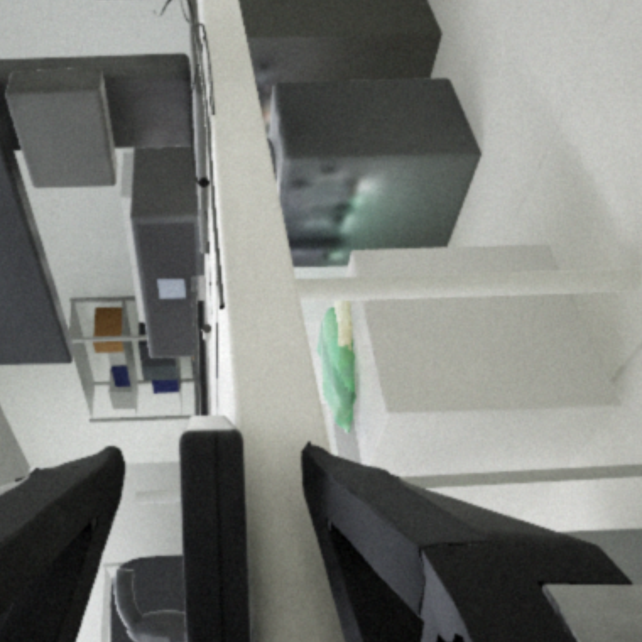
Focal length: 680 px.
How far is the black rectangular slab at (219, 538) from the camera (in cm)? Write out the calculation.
Actual size: about 1.4 cm
Opposite edges: (182, 540), (246, 538)
Size in pixels = sqrt((246 - 182)^2 + (540 - 538)^2) = 64 px
Distance from the camera = focal length * actual size / size in pixels = 680 * 1.4 / 64 = 14.9 cm
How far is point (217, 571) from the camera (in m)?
0.144
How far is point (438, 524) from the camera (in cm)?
10.1
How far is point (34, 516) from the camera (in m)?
0.107
